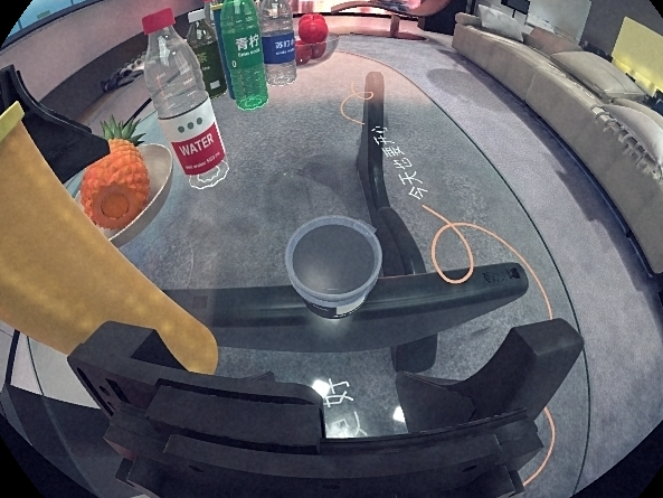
The depth of the red capped water bottle located at column 205, row 160 is 27.6cm.
Along the optical axis, the red fruit located at column 308, row 30 is offset behind the green soda bottle located at column 237, row 35 by 13.7cm.
From the lens, the surface at column 491, row 146 is about 100.0cm away.
